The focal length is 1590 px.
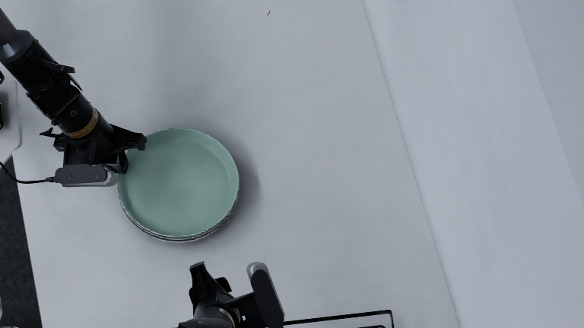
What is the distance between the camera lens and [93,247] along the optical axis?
2395 mm

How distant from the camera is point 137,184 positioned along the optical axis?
7.936 feet

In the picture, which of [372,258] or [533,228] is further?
[372,258]

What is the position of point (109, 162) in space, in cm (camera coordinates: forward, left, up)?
(234.3, 26.9, 0.3)

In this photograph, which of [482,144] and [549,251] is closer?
[549,251]

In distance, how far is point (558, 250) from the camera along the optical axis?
5.891ft

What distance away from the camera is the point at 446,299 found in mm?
2380

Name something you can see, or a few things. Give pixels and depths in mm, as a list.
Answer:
- black dish rack (293, 321): 2217 mm
- pale green plate (198, 181): 2427 mm

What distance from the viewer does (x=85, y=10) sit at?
258.3 centimetres

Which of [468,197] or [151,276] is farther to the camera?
[151,276]

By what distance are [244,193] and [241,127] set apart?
0.373 ft

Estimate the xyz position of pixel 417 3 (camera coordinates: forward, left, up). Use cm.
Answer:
(223.3, -17.6, 22.5)

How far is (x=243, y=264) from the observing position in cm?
239.2

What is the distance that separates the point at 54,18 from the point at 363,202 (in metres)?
0.588

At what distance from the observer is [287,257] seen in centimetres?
240.1

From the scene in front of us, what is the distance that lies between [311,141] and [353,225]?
0.512 feet

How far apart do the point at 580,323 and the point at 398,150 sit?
30.15 inches

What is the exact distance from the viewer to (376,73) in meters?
2.551
